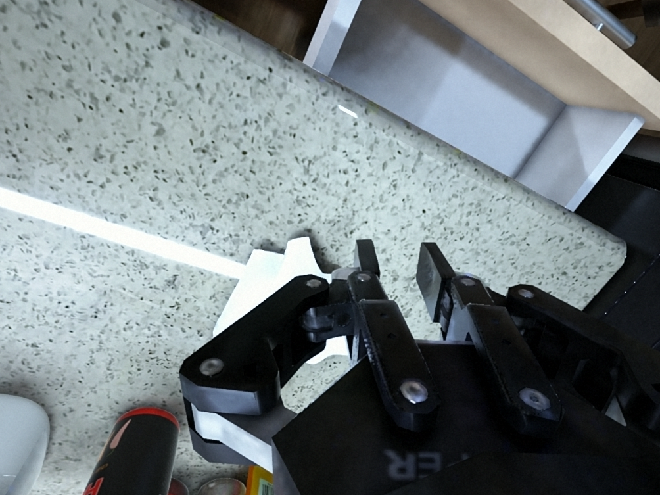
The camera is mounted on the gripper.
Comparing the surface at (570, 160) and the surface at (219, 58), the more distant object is the surface at (570, 160).
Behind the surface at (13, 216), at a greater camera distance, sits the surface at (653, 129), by 10.8 cm.
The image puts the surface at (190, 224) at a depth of 21.6 cm.
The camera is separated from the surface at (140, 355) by 25.3 cm.
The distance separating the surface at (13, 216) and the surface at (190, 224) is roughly 9.5 cm.
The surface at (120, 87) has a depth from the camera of 17.7 cm.
